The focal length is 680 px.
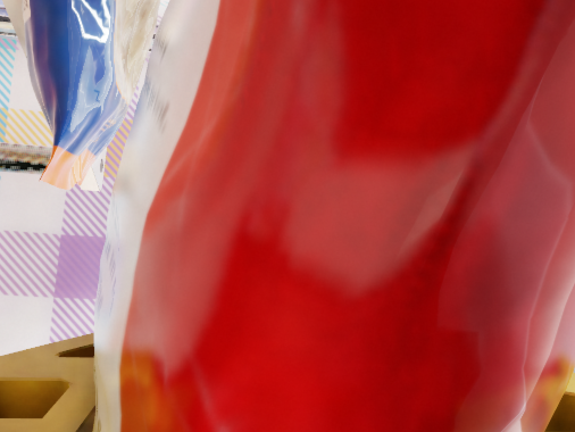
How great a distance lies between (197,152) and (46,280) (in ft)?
3.078

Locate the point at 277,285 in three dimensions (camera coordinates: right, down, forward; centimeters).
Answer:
(0.0, 0.3, 3.4)

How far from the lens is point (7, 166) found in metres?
0.559

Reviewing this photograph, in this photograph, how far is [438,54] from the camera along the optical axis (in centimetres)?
2.9

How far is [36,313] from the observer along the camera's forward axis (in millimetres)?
903

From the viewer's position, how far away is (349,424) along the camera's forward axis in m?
0.037

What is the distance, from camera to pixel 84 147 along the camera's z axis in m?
0.331

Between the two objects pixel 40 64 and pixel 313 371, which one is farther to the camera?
pixel 40 64

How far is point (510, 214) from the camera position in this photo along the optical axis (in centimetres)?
3.3

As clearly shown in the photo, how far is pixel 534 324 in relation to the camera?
0.123 ft

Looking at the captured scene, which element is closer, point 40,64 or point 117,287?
point 117,287

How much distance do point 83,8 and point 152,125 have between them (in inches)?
11.07

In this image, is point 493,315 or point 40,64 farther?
point 40,64

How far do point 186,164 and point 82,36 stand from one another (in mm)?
283

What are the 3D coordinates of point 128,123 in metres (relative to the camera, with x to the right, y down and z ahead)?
(-0.227, -0.133, 0.989)

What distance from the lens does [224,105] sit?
0.114 feet

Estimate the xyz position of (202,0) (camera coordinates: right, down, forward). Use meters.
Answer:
(-0.005, -0.012, 0.039)

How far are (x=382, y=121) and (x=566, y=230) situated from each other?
0.013m

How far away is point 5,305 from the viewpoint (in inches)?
35.42

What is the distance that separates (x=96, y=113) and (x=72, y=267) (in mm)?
653
